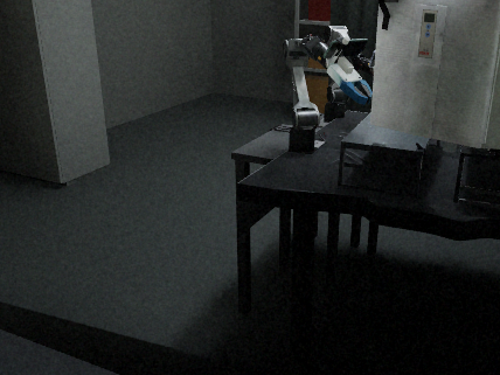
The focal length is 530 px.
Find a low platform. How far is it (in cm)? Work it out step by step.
Position in the image: (376, 139)
Endpoints: (341, 143), (420, 175)
Size in the image = √((420 − 341)² + (175 − 143)²) = 85 px
Real size ≈ 25.6 cm
Depth = focal length × real size / size in the image = 530 × 25.6 / 85 = 159.6 cm
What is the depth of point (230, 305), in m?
2.30
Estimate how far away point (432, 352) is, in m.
2.04
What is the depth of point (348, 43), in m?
1.65
